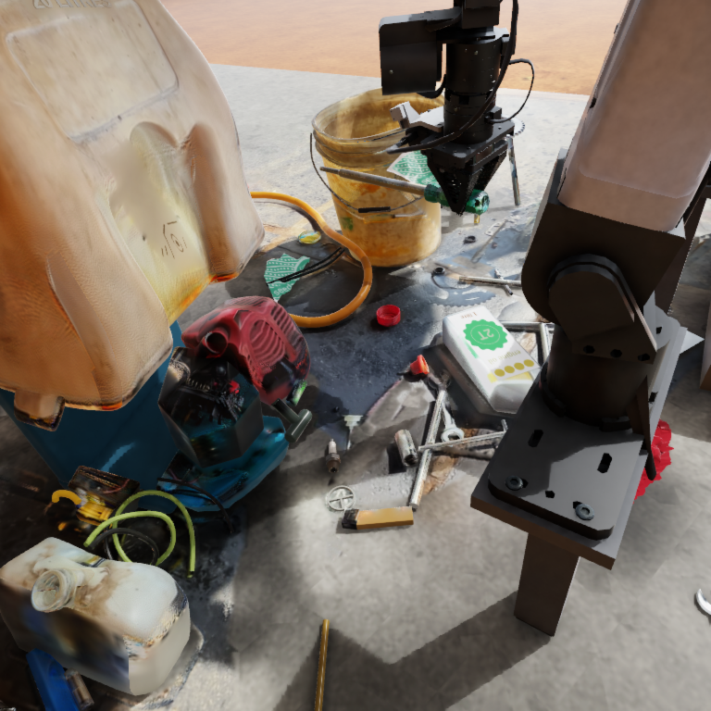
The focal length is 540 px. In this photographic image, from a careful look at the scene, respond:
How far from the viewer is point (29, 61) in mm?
408

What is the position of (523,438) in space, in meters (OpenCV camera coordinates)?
(0.103, 0.051, 0.328)

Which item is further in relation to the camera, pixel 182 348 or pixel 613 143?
pixel 182 348

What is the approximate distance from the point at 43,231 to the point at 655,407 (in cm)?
45.9

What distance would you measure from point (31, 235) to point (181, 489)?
378mm

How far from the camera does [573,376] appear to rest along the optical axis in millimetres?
316

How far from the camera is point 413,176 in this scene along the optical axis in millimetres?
910

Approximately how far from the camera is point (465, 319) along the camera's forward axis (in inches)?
33.68

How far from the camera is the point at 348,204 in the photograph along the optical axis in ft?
3.38

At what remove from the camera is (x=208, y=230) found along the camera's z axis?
0.64 m

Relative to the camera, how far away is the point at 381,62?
0.55 meters

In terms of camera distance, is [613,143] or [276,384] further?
[276,384]

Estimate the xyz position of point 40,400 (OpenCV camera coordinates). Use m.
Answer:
(-0.317, 0.045, 0.538)

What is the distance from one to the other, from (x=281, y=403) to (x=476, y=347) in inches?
12.09

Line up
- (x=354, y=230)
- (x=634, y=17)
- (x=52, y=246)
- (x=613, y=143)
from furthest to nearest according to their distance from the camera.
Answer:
(x=354, y=230) → (x=52, y=246) → (x=613, y=143) → (x=634, y=17)

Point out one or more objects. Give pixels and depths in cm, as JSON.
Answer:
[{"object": "orange hose", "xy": [312, 211], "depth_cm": 130.1}, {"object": "small white fuel tank", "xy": [140, 615], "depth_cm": 48.4}, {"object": "white oil bottle", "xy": [485, 367], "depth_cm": 77.0}, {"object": "flat yellow-tan block", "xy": [395, 516], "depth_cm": 65.6}, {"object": "long green-handled screwdriver", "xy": [430, 193], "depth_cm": 71.9}]

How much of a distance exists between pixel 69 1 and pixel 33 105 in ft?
0.35

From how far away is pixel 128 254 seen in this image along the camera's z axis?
1.614ft
